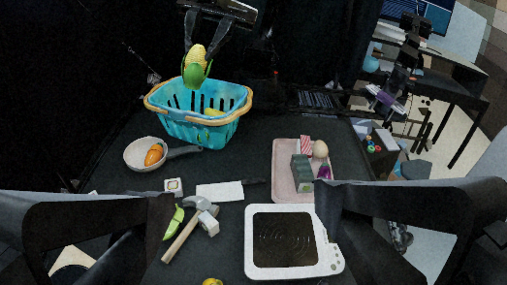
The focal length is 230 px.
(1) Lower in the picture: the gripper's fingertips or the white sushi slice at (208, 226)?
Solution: the white sushi slice at (208, 226)
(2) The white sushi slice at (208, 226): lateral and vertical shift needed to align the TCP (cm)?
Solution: left by 5.2 cm and down by 19.6 cm
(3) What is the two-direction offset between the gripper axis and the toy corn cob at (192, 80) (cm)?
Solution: left by 7.9 cm and up by 5.6 cm
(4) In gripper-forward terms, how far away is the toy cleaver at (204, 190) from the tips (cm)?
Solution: 36.5 cm
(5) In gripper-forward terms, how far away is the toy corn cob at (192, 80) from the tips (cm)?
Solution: 30.3 cm
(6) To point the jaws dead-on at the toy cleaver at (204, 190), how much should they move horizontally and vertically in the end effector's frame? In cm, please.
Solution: left by 7.5 cm and down by 17.8 cm
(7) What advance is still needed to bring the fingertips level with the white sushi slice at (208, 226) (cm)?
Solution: 25.2 cm
